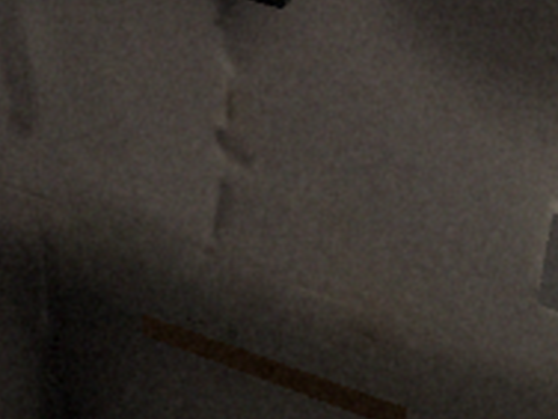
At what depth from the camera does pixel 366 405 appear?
185.1 cm

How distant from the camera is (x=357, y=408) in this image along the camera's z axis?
6.100 ft

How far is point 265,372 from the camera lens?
189.6 centimetres

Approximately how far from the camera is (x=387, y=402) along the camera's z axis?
6.042 ft

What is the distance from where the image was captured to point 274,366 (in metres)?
1.884

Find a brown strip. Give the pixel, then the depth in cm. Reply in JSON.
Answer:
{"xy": [345, 393], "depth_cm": 185.5}

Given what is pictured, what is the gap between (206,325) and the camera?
75.03 inches

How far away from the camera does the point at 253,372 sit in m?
1.904
